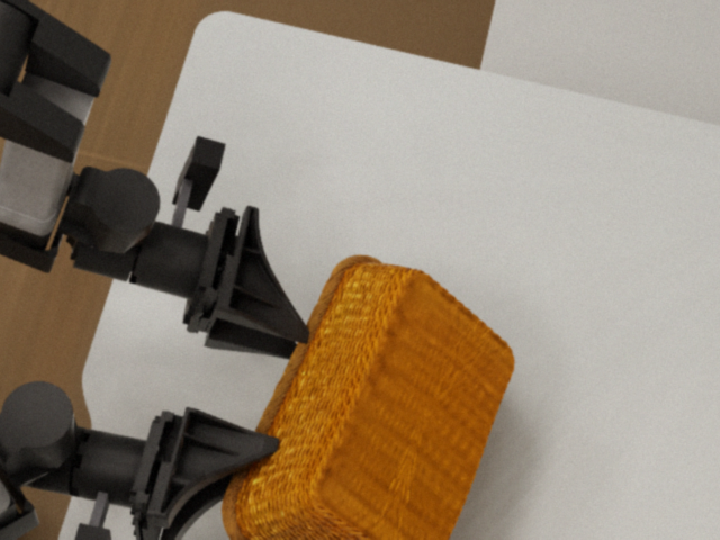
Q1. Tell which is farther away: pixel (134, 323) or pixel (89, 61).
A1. Pixel (134, 323).

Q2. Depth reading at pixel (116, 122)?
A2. 3.46 m.

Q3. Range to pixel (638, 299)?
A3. 2.50 m.

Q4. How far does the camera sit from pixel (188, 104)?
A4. 2.58 m.

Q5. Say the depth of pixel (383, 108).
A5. 2.58 m.

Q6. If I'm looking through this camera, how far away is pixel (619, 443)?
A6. 2.44 m.

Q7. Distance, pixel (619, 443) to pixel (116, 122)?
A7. 1.20 m.

